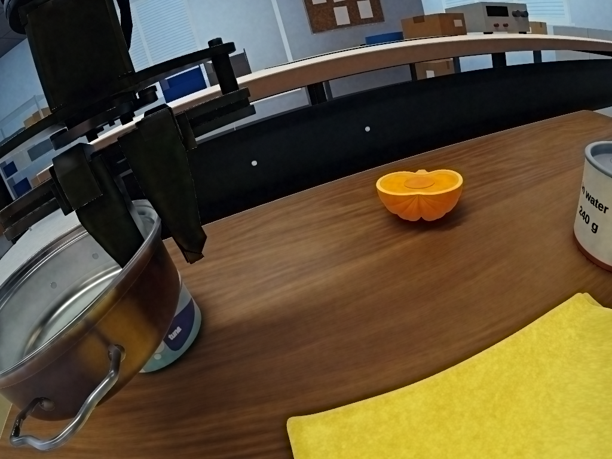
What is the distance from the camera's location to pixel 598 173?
0.11 m

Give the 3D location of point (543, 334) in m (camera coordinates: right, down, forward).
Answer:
(0.102, 0.045, 0.104)

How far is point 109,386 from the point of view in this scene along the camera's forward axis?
46 mm

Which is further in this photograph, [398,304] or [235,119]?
[398,304]

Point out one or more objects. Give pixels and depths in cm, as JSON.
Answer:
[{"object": "orange toy pumpkin", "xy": [415, 189], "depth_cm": 19.3}]

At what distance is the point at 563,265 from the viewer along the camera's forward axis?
13.7 cm

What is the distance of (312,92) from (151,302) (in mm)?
925

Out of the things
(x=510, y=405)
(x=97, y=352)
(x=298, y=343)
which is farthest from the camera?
(x=298, y=343)

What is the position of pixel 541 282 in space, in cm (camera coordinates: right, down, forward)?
(12.5, 2.8, 13.5)

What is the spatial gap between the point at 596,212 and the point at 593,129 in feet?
0.93

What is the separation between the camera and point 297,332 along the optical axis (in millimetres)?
157

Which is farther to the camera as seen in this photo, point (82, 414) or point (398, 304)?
point (398, 304)

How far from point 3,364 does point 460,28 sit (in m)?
1.15

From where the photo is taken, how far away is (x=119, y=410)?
0.428ft

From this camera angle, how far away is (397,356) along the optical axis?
12.9 cm

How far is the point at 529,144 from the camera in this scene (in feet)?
0.90

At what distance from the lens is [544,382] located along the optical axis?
0.285 ft

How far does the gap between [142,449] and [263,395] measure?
0.220ft
